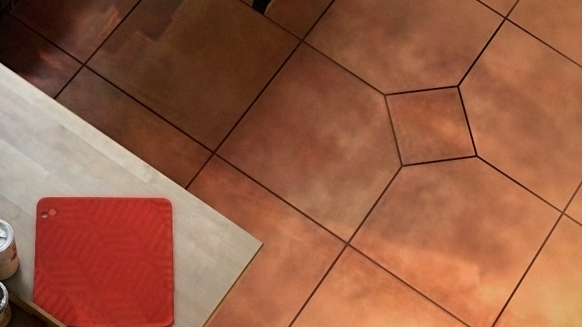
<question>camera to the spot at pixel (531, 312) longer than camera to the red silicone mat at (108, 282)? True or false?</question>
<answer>true</answer>
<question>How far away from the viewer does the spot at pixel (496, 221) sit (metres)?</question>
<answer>2.84 m</answer>
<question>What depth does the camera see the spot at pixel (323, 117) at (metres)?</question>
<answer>2.88 m</answer>
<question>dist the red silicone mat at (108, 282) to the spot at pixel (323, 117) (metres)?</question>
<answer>1.25 m</answer>
